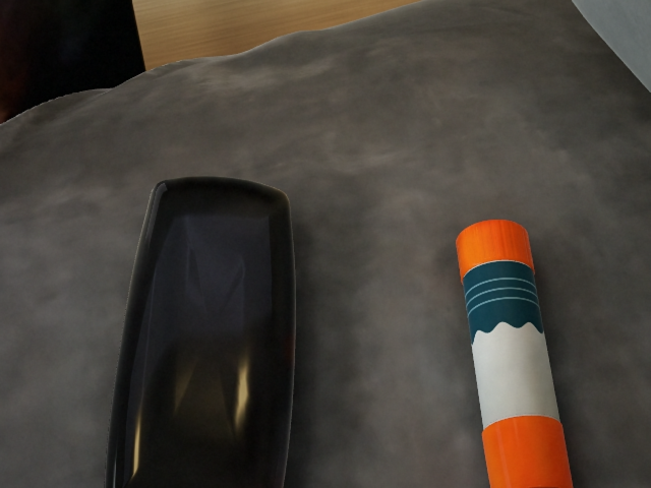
- the black case near x=178, y=322 depth estimate: 41.1 cm
- the glue stick near x=495, y=263 depth estimate: 41.5 cm
- pixel x=104, y=20 depth estimate: 66.5 cm
- pixel x=10, y=51 depth estimate: 66.3 cm
- pixel x=149, y=217 depth estimate: 44.5 cm
